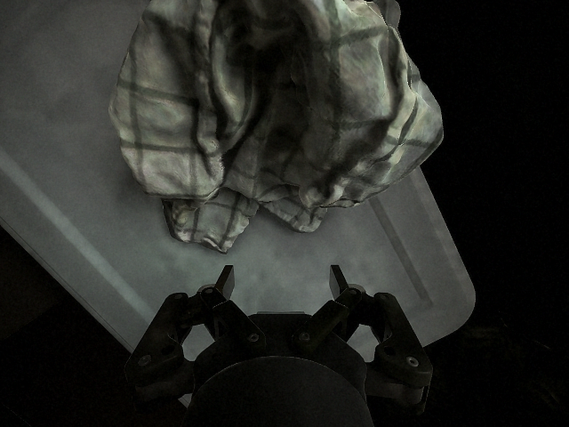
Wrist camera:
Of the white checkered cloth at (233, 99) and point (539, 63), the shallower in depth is the white checkered cloth at (233, 99).
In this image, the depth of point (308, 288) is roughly 0.290 m.
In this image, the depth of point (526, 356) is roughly 0.283 m.
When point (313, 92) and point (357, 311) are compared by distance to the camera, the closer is point (313, 92).
